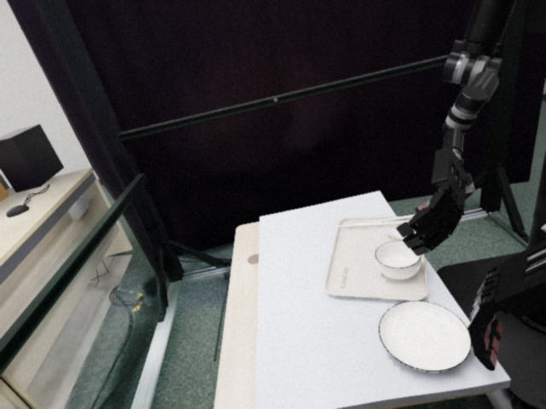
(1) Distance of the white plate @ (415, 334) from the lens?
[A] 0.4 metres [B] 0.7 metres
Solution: [B]
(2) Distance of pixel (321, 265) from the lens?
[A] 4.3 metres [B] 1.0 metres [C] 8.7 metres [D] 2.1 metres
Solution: [B]
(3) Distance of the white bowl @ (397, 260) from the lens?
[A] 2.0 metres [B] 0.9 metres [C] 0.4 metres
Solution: [B]
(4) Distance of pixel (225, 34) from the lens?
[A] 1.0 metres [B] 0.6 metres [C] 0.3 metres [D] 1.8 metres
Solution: [D]
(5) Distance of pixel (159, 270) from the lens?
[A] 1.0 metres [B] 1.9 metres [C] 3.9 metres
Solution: [B]
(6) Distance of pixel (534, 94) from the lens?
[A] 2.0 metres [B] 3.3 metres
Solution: [A]
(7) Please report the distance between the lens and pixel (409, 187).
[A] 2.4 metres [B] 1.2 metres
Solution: [A]
